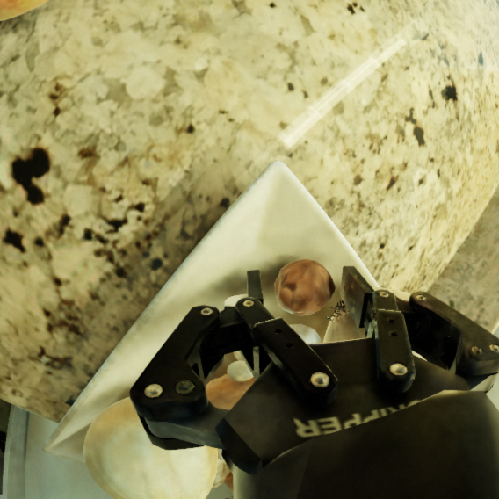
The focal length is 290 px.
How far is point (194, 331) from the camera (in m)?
0.11
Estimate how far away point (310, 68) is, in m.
0.14
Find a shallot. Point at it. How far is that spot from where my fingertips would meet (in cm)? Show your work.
Where the fingertips would meet: pixel (299, 281), depth ≈ 17.4 cm
Shallot: pixel (314, 288), depth ≈ 15.4 cm
Forward = object depth − fingertip depth = 15.4 − 17.4 = -2.0 cm
Right of the fingertips ≈ 0.5 cm
Down from the fingertips ≈ 0.2 cm
Distance = √(forward² + right² + down²) = √((-2.0)² + 0.5² + 0.2²) = 2.1 cm
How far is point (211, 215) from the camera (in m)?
0.16
